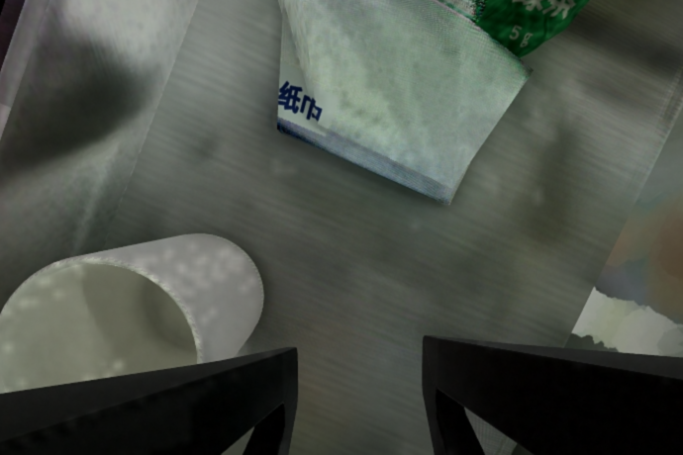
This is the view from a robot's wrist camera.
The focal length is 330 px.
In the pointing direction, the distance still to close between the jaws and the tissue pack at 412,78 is 10.6 cm.
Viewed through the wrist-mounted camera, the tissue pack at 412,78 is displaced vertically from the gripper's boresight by 10.7 cm up.
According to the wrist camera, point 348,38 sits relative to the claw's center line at 12.6 cm up.
